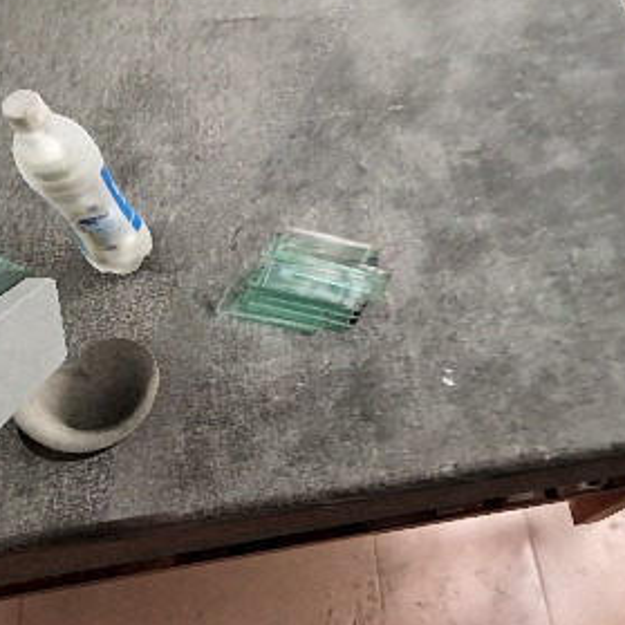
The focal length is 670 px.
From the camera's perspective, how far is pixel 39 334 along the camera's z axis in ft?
0.262

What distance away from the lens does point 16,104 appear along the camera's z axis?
49.0cm

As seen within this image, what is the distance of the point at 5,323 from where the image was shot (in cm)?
7.3

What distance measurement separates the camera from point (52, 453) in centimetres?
60.0

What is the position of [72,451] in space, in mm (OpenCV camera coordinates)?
(-197, 112, 587)

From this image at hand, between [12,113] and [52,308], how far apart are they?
1.530 feet

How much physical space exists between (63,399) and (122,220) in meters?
0.163

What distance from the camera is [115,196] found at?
59.1 centimetres

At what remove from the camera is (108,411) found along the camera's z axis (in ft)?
1.982

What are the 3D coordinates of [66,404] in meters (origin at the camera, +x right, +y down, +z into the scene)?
(-0.210, 0.076, 0.606)

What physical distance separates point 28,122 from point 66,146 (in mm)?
34

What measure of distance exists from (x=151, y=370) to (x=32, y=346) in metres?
0.539

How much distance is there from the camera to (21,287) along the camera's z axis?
80 mm

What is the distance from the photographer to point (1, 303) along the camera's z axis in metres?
0.075
